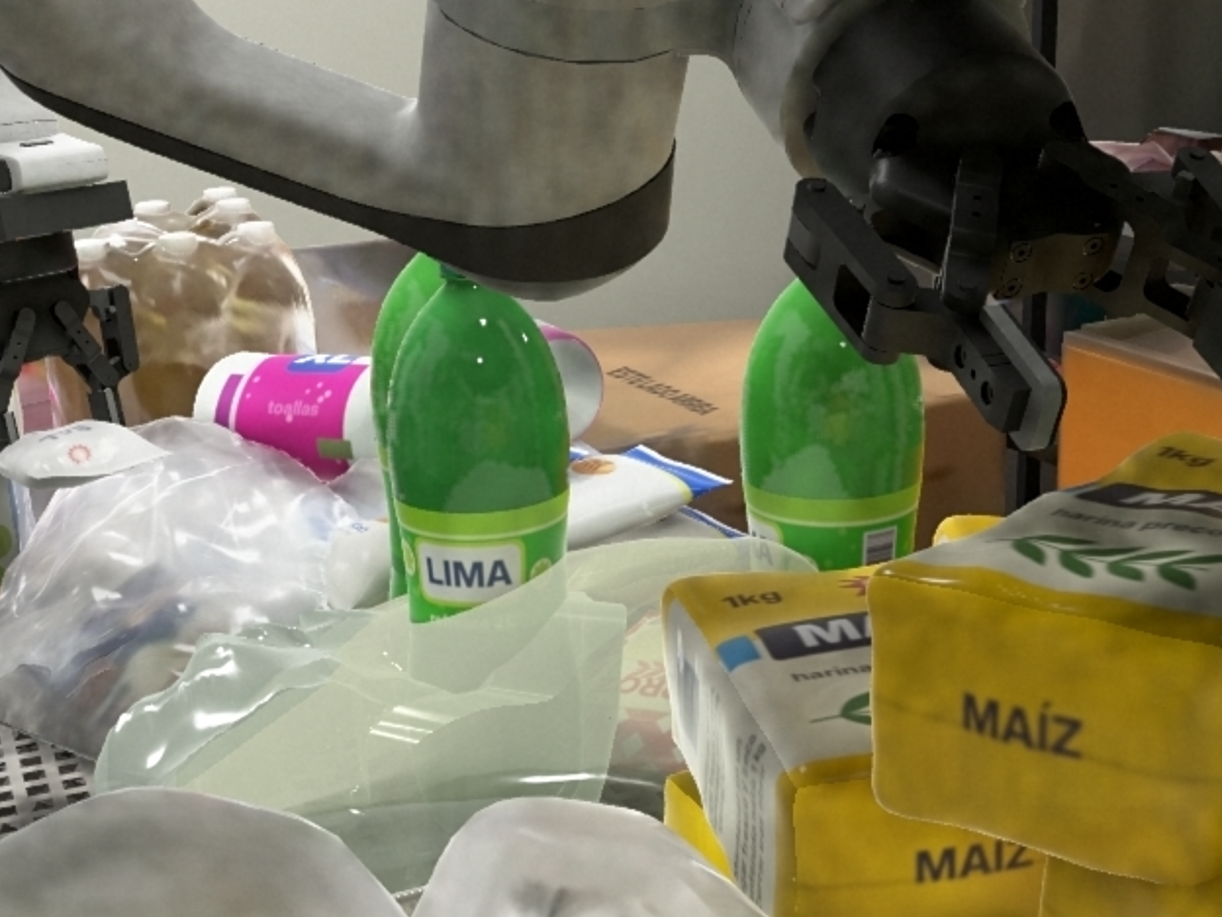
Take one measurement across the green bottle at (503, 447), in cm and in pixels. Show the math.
True span ≈ 9.9 cm
Edge pixels: (388, 447), (569, 447)
Apparent span = 569 − 388 = 181 px
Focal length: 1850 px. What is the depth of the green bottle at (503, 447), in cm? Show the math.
Distance from the camera = focal length × true span / apparent span = 1850 × 9.9 / 181 = 101.2 cm
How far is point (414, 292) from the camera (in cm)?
109.9
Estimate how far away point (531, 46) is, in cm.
62.0
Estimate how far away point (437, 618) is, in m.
1.032
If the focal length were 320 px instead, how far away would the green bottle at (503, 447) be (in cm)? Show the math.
Distance from the camera = focal length × true span / apparent span = 320 × 9.9 / 181 = 17.5 cm
